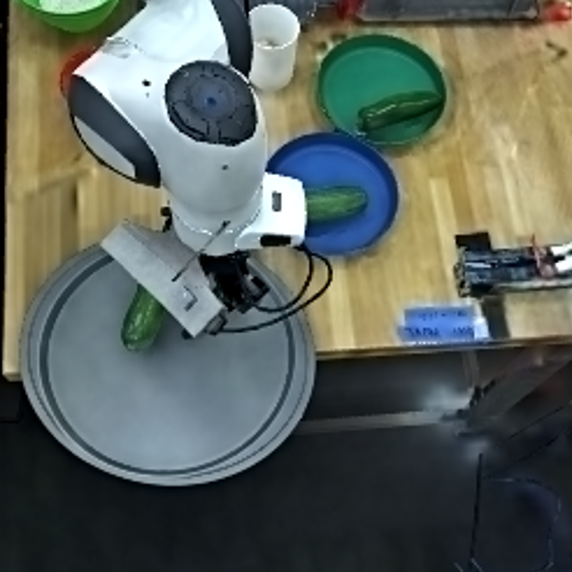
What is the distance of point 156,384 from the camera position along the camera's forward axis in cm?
86.6

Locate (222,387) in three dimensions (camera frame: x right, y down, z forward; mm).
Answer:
(-79, 125, 869)

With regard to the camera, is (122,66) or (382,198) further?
(382,198)

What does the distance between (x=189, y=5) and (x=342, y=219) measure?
399 mm

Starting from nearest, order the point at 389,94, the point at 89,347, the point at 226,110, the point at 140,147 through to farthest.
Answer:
the point at 226,110, the point at 140,147, the point at 89,347, the point at 389,94

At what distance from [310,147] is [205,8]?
1.293 feet

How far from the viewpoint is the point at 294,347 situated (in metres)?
0.890

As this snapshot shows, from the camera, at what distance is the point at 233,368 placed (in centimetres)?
88.0

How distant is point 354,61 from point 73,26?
15.40 inches

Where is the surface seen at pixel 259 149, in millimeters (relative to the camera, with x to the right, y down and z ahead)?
(-21, -106, 598)

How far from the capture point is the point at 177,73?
57.5 cm

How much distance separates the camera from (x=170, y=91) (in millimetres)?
568

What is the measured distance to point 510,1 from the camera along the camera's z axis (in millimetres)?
1130

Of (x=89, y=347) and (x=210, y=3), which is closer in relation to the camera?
(x=210, y=3)

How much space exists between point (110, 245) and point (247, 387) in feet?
0.842

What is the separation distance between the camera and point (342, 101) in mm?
1064

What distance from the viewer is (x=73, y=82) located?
0.628 metres
